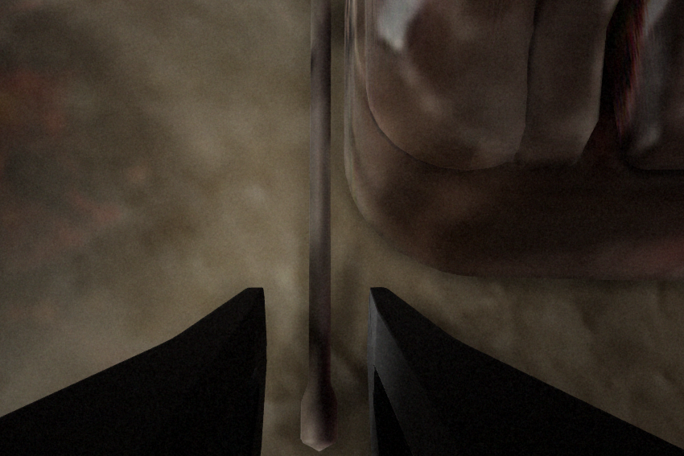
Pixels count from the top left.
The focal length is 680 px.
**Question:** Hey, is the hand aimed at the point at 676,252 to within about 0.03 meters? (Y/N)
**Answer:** N.

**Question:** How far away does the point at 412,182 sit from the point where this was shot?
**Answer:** 0.112 meters.

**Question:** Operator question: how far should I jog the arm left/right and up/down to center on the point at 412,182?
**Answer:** 0.016 meters right, 0.022 meters up.

